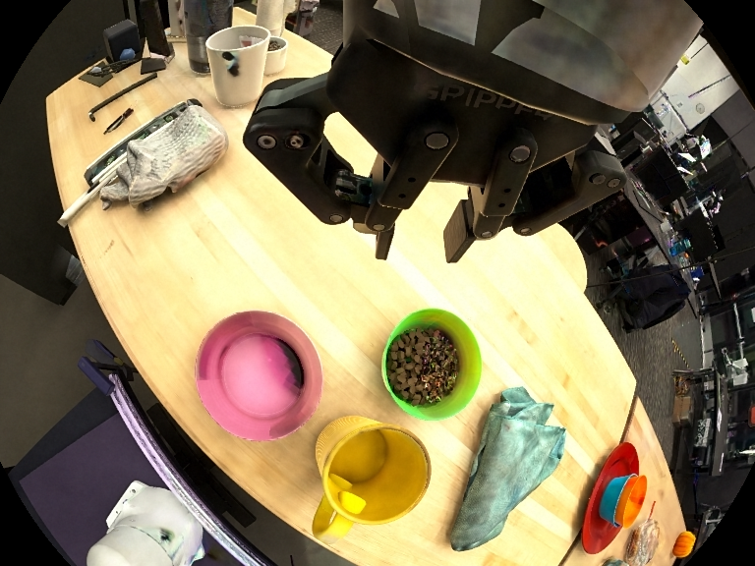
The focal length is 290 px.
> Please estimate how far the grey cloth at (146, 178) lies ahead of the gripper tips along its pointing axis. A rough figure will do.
The approach depth from the fingertips to the grey cloth at (146, 178) is about 2 inches.
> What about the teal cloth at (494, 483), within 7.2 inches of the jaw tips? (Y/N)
N.
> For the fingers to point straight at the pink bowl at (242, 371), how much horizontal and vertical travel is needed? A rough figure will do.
Lining the jaws up with the pink bowl at (242, 371) requires a translation of 6 inches to the left and 3 inches down.
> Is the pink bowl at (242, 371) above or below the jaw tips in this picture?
In the picture, the pink bowl at (242, 371) is below the jaw tips.
